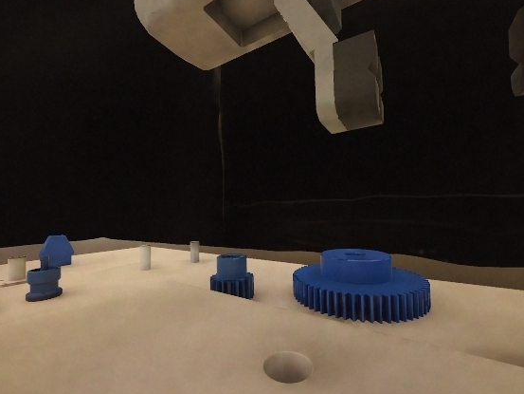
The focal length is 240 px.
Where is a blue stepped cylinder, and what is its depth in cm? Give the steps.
Position in the image: (41, 281)
Opposite edges: (44, 255), (44, 300)
Size in the image = 300 - 255 = 45 px
Physical size ≈ 2.3 cm
Distance from the camera = focal length · physical size / size in the image = 240 · 2.3 / 45 = 12.3 cm
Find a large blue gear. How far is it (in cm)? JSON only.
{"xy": [354, 293], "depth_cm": 9.2}
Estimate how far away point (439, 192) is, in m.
0.585
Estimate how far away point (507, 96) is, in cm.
55.1
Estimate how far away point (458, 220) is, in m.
0.561
